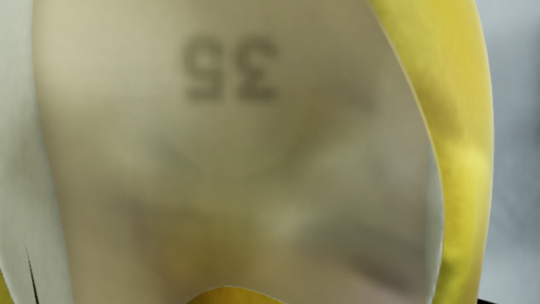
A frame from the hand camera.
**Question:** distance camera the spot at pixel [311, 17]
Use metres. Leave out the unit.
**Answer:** 0.099

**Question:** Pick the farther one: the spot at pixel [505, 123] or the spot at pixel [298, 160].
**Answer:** spot at pixel [505, 123]

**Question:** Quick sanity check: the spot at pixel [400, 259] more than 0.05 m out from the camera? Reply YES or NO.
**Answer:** YES

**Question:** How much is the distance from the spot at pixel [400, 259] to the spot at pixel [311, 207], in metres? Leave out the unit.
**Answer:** 0.018

